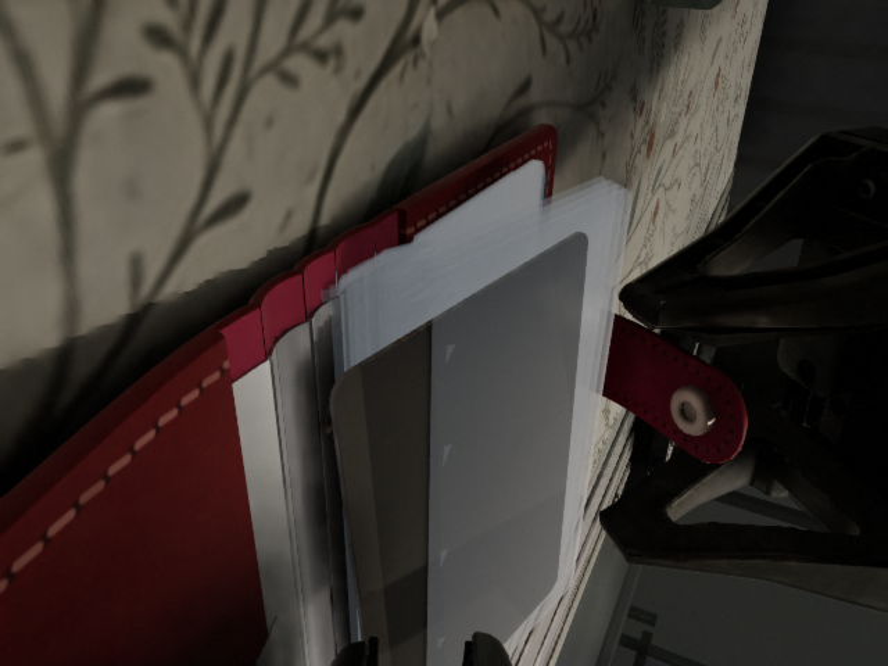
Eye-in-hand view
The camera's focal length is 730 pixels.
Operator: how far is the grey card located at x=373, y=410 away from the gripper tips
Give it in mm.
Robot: Approximately 36 millimeters.
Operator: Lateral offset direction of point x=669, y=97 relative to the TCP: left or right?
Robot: My answer: right.
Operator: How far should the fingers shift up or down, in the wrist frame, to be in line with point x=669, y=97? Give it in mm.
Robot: Go 27 millimeters up.
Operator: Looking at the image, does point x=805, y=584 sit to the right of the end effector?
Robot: Yes.
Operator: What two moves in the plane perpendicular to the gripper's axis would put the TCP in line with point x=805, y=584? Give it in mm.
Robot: Move 89 millimeters right and 51 millimeters down.
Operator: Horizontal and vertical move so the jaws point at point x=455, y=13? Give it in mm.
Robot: About 6 millimeters right and 74 millimeters up.
